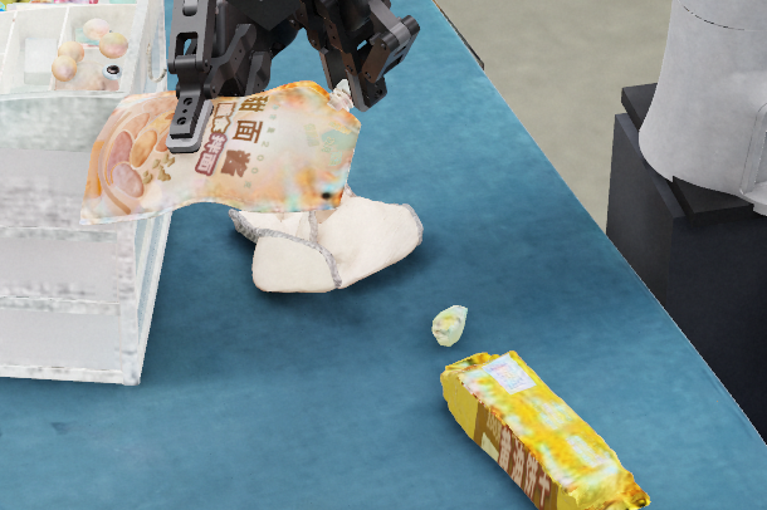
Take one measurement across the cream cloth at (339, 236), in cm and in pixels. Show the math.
Physical size ≈ 12.6 cm
Opposite edges: (254, 255), (418, 219)
Size in the image = √((418 - 254)² + (255 - 219)²) = 168 px
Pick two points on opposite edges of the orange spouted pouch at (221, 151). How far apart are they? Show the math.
Physical size ≈ 17.2 cm
Opposite edges: (90, 159), (355, 143)
Size in the image = √((355 - 90)² + (159 - 143)²) = 265 px
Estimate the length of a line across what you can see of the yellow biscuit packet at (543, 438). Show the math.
Physical size ≈ 6.2 cm
Opposite edges: (506, 473), (573, 410)
Size in the image = √((573 - 506)² + (473 - 410)²) = 92 px
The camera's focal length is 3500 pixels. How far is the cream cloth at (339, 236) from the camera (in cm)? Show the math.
Distance from the camera = focal length × physical size / size in the image = 3500 × 12.6 / 168 = 262.5 cm
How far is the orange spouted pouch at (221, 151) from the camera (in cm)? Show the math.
Distance from the camera = focal length × physical size / size in the image = 3500 × 17.2 / 265 = 227.2 cm
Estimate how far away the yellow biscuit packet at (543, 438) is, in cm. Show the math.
Distance from the camera = focal length × physical size / size in the image = 3500 × 6.2 / 92 = 235.9 cm
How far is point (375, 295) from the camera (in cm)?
254.2
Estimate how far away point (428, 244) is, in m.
2.590
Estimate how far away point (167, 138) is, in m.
2.168
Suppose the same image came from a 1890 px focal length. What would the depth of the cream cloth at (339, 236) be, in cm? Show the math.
Distance from the camera = focal length × physical size / size in the image = 1890 × 12.6 / 168 = 141.8 cm
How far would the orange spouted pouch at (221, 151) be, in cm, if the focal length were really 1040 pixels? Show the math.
Distance from the camera = focal length × physical size / size in the image = 1040 × 17.2 / 265 = 67.5 cm
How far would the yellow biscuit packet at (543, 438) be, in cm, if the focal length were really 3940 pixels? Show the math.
Distance from the camera = focal length × physical size / size in the image = 3940 × 6.2 / 92 = 265.5 cm
